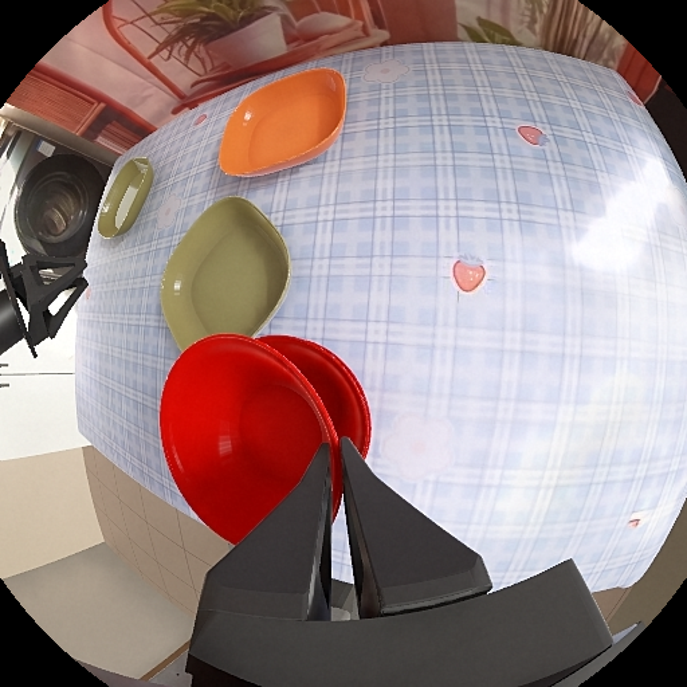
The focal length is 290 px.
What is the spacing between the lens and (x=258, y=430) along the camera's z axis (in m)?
0.16

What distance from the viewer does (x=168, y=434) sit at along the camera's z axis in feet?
0.45

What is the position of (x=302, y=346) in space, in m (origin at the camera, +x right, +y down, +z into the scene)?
(-0.024, 0.002, 0.169)

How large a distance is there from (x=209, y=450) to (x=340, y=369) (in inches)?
3.73

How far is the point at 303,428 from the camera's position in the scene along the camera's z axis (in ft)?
0.50

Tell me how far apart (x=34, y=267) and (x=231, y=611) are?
1.097 ft

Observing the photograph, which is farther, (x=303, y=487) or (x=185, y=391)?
(x=185, y=391)

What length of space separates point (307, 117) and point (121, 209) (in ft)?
1.22

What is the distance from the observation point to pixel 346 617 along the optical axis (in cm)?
30.7

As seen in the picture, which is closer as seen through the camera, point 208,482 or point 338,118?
point 208,482

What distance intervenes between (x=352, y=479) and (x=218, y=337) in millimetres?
86

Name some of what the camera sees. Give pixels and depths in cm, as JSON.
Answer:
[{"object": "green square dish", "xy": [209, 295], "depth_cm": 26.5}, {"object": "orange square dish", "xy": [290, 125], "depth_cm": 24.6}]

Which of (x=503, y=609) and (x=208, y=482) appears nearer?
(x=503, y=609)

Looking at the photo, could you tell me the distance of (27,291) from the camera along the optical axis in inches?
5.60

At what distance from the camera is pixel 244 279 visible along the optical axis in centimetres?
25.1

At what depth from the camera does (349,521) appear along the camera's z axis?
3.33 inches

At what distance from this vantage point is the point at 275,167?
0.22m

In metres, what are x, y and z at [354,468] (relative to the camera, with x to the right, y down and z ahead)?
(0.003, 0.036, 0.077)
